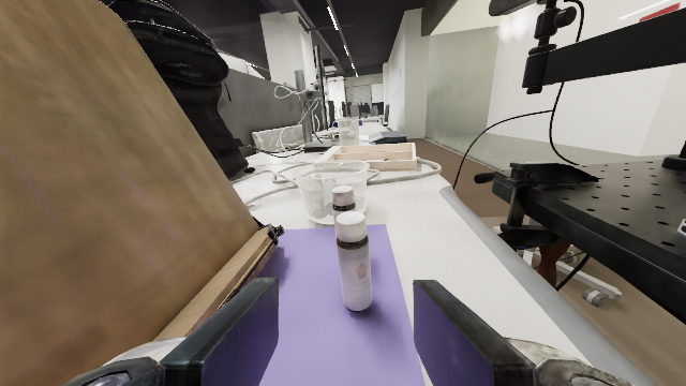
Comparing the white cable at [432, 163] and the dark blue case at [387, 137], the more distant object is the dark blue case.
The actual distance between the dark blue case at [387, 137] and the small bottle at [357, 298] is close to 75cm.
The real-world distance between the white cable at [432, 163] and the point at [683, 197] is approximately 36cm.
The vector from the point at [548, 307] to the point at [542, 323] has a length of 2cm.
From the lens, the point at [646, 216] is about 20cm away.
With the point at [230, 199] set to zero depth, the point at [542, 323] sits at -8cm.
